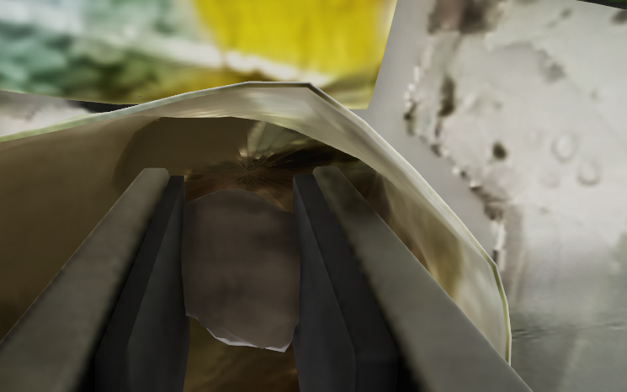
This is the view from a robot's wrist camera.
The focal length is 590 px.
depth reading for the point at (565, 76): 17 centimetres
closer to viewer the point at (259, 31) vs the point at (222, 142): the point at (259, 31)
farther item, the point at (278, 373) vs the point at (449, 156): the point at (449, 156)
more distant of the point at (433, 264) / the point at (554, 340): the point at (554, 340)
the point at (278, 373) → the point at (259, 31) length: 7 centimetres
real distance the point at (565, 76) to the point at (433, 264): 10 centimetres
